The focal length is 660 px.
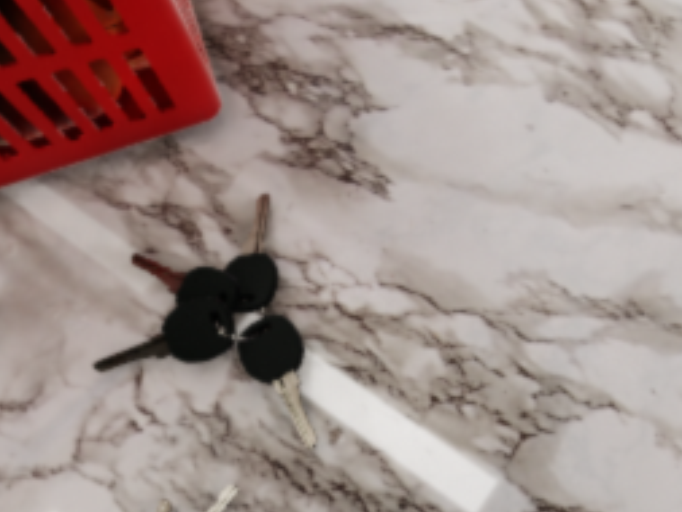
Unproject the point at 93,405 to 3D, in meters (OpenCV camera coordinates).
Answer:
(-0.098, 0.066, 0.324)

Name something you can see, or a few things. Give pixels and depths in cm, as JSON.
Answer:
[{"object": "black headed keys", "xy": [262, 348], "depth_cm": 30.5}]

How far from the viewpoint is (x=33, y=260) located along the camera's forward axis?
0.371 meters

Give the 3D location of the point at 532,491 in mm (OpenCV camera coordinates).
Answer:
(76, 95, 249)

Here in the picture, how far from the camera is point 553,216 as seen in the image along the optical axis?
30.6 centimetres

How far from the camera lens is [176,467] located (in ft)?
0.980

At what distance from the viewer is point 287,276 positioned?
0.330m

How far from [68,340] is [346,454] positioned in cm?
13.9

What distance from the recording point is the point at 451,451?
26.7 cm

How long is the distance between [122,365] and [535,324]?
181 mm

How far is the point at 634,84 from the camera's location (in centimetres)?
33.1

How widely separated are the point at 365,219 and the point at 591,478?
163 millimetres

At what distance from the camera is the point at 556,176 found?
31.7cm

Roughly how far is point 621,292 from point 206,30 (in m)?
0.280

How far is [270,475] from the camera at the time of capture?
0.935 ft
